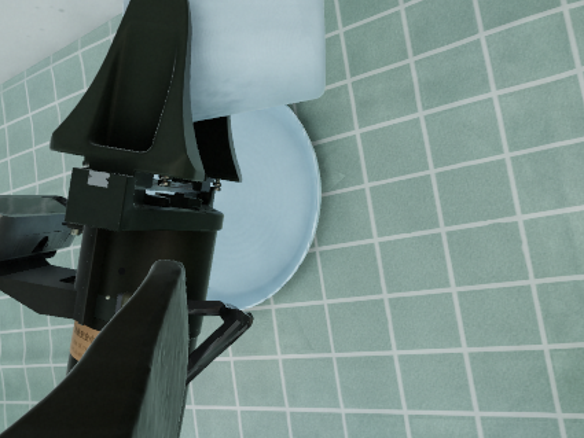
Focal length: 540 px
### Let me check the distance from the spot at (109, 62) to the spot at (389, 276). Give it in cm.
Approx. 24.1 cm

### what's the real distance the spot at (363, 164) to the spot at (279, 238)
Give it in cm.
Approx. 8.6 cm

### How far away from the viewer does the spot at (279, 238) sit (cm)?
Approx. 41.6 cm

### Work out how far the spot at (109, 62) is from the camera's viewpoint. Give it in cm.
Approx. 20.2 cm

